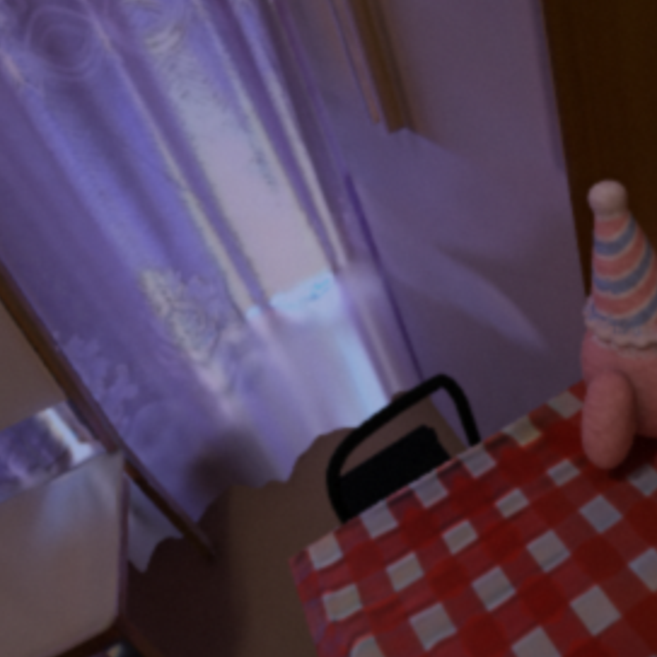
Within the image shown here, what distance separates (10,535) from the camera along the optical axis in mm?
1197

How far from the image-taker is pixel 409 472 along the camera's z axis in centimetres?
110.0

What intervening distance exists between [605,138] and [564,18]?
4.46 inches

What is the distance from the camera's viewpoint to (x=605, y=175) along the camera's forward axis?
1.563 ft

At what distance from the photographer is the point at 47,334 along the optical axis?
115.7 centimetres

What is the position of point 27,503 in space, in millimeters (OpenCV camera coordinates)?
(-543, 302, 1243)

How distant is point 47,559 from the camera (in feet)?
3.677

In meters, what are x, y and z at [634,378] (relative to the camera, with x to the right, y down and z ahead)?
(0.242, 0.036, 0.457)

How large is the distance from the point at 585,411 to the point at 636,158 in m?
0.223

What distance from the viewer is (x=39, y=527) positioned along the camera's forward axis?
118.3 cm

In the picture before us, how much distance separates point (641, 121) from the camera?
0.459 metres

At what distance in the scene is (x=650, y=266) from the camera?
17.27 inches
